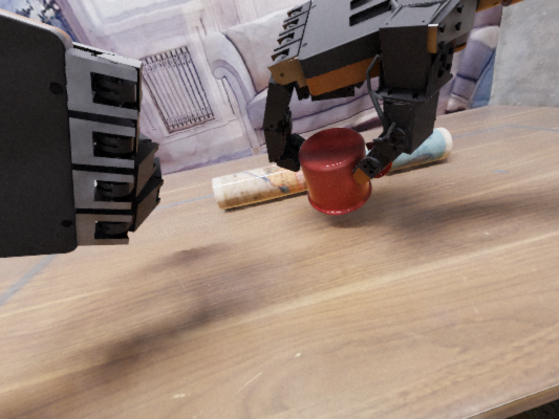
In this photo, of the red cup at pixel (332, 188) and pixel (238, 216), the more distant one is pixel (238, 216).
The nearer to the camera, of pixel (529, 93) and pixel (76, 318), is pixel (76, 318).
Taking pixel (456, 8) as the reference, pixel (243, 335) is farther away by 0.09 meters.
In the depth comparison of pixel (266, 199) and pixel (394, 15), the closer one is pixel (394, 15).
